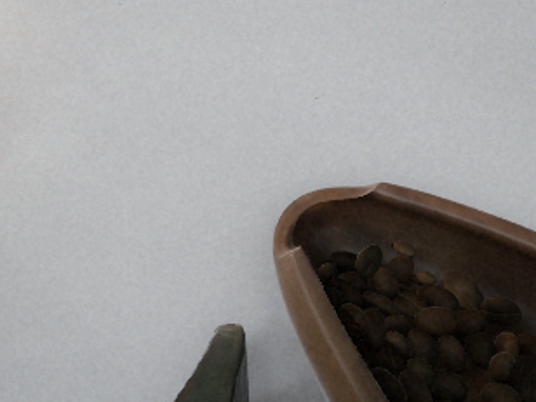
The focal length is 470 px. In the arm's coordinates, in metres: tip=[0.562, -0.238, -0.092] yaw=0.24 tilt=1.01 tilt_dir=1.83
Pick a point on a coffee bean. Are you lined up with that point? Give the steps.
Coffee bean: at (463, 293)
Where the gripper would land if it went straight down: (447, 354)
Offset right in the picture ≈ 0.010 m
Offset up in the picture ≈ 0.016 m
Picture right, in the arm's axes = (cos(yaw), sin(yaw)) = (cos(0.24), sin(0.24)) = (0.971, 0.238)
Picture up, in the arm's axes = (-sin(yaw), cos(yaw)) = (-0.238, 0.971)
Move = offset right * picture right + offset up * picture up = 0.010 * (0.971, 0.238) + 0.016 * (-0.238, 0.971) = (0.006, 0.018) m
Goal = tip + move = (0.562, -0.238) + (0.006, 0.018) = (0.568, -0.220) m
Distance to move = sqrt(0.006^2 + 0.018^2) = 0.019 m
Lined up (within 0.02 m)? 0.019 < 0.02, so yes
